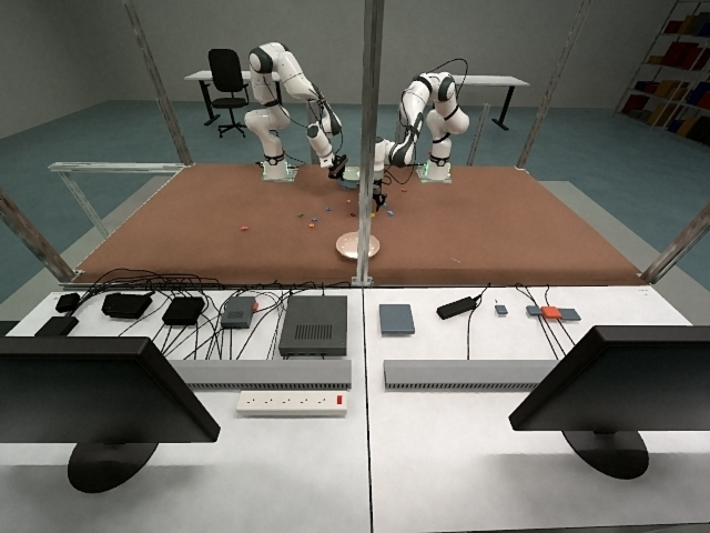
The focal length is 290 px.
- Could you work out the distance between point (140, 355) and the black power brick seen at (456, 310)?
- Around 92.1 centimetres.
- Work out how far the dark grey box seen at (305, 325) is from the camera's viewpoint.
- Around 94.6 centimetres.
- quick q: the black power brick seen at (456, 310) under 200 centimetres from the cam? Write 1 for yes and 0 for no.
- 1
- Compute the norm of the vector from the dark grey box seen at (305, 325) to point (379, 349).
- Around 25.7 centimetres.
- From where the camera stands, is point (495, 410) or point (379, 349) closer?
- Point (495, 410).
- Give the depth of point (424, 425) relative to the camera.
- Around 76.9 centimetres.
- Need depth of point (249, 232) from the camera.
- Around 140.4 centimetres.
